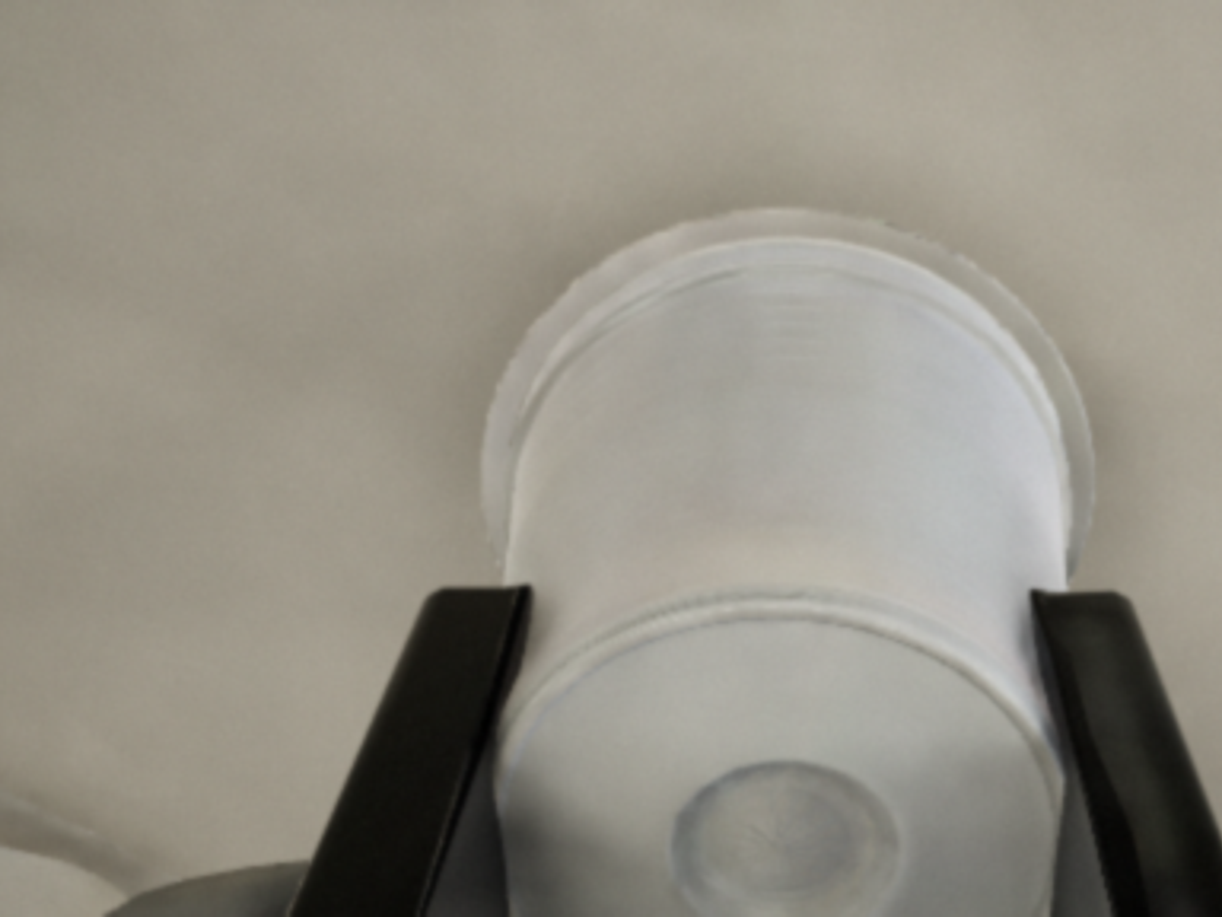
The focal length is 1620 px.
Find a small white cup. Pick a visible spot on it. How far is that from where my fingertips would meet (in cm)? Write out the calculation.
Where the fingertips would meet: at (782, 682), depth ≈ 11.6 cm
Small white cup: at (765, 619), depth ≈ 9.2 cm
Forward = object depth − fingertip depth = 9.2 − 11.6 = -2.4 cm
Right of the fingertips ≈ -0.1 cm
Down from the fingertips ≈ -0.7 cm
Total distance = √(forward² + right² + down²) = √((-2.4)² + (-0.1)² + (-0.7)²) = 2.5 cm
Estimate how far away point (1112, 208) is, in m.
0.15
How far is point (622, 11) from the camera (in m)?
0.14
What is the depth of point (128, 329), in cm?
15.8
